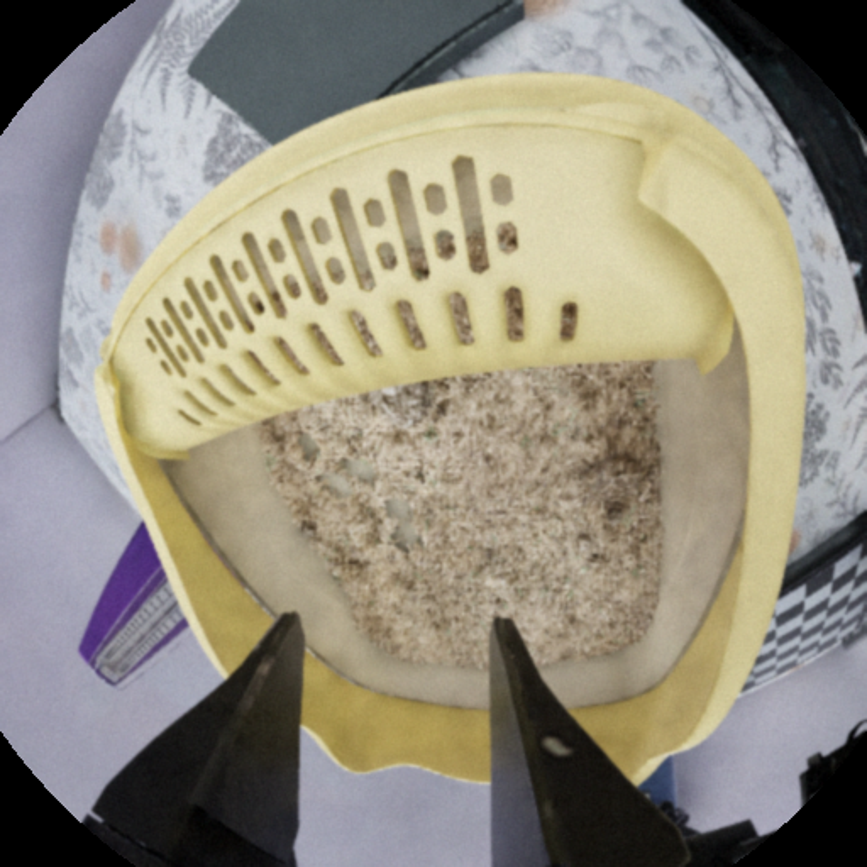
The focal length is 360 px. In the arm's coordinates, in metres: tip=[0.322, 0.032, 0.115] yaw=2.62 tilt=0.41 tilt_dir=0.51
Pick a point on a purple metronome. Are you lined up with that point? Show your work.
Purple metronome: at (107, 613)
Spot straight below the gripper: (460, 446)
Error right in the picture ≈ -0.257 m
Error up in the picture ≈ -0.113 m
Picture right, in the arm's axes = (cos(yaw), sin(yaw)) = (cos(2.62), sin(2.62)) = (-0.867, 0.498)
Picture up, in the arm's axes = (-sin(yaw), cos(yaw)) = (-0.498, -0.867)
Move = error right · picture right + error up · picture up = -0.257 · (-0.867, 0.498) + (-0.113) · (-0.498, -0.867) = (0.279, -0.030) m
Target = tip + move = (0.322, 0.032) + (0.279, -0.030) = (0.601, 0.002) m
Distance to move = √(0.279² + (-0.030)²) = 0.281 m
Lined up (within 0.02 m)? 0.281 ≥ 0.02, so no
